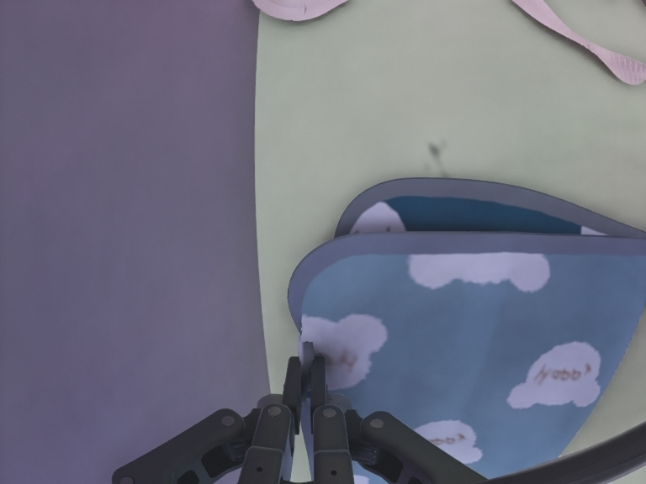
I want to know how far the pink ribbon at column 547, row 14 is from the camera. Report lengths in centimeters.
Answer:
~8.4 cm
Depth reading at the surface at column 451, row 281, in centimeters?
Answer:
~12.6 cm
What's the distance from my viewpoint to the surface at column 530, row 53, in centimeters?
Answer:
~9.8 cm
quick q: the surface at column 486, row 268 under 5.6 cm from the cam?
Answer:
no
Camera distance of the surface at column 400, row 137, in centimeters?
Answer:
~13.6 cm
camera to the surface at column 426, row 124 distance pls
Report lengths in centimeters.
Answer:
~13.0 cm
